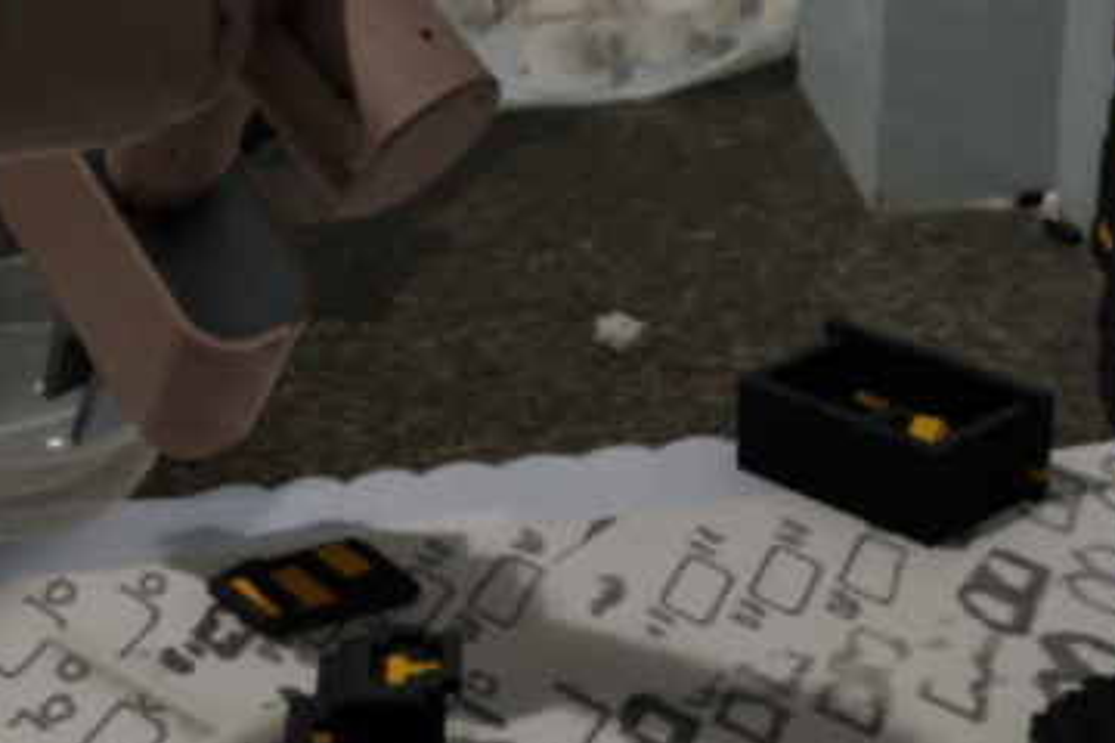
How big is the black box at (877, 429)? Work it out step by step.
True size ≈ 14.0 cm
Edge pixels: (737, 381), (1046, 489)
Size in pixels = √((1046 - 737)² + (489 - 381)²) = 327 px
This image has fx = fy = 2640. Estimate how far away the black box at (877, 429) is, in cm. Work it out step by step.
Depth = focal length · true size / size in pixels = 2640 · 14.0 / 327 = 113.0 cm
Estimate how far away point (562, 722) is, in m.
0.988
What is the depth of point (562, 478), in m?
1.173
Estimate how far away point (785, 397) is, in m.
1.136
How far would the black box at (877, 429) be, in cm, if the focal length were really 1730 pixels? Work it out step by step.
Depth = focal length · true size / size in pixels = 1730 · 14.0 / 327 = 74.1 cm
